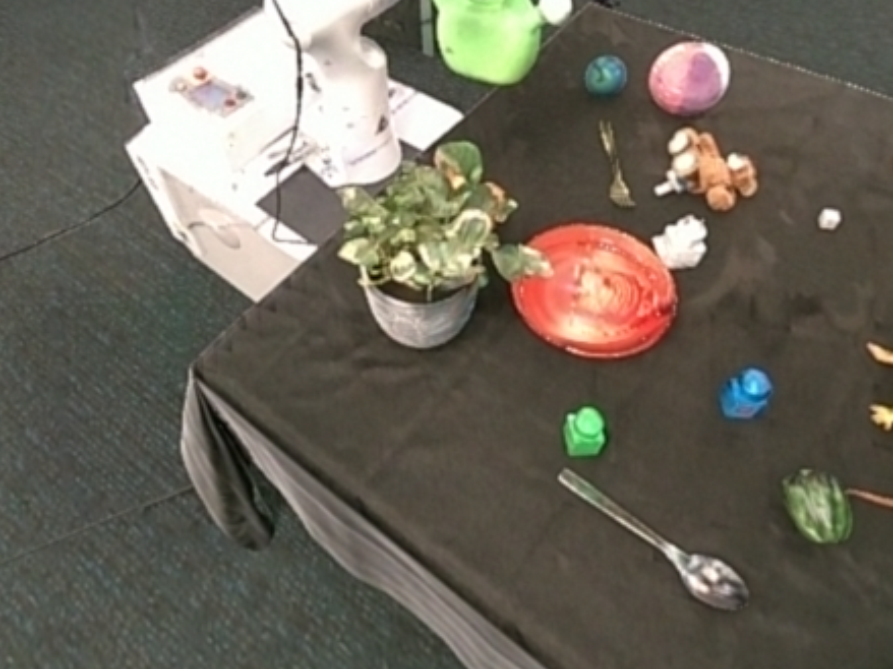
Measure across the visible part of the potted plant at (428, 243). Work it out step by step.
True size ~ 18.2 cm
Opposite edges: (360, 284), (510, 196)
Apparent size = sqrt((510 - 360)**2 + (284 - 196)**2) = 174 px
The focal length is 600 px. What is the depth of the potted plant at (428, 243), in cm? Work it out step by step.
Distance = focal length * true size / apparent size = 600 * 18.2 / 174 = 62.8 cm
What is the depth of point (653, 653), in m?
0.536
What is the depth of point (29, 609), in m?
1.096
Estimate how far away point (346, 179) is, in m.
1.095
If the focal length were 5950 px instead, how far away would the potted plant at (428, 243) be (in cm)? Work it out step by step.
Distance = focal length * true size / apparent size = 5950 * 18.2 / 174 = 622.4 cm
